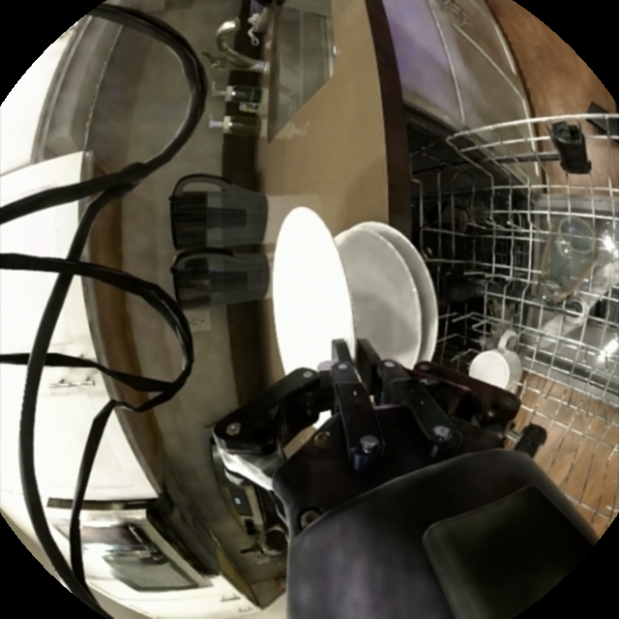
(1) What's the hand-relative offset to the clear glass container? A rough figure will do. Say it as you would aloud.
Solution: Right eleven inches; up three inches; forward two inches
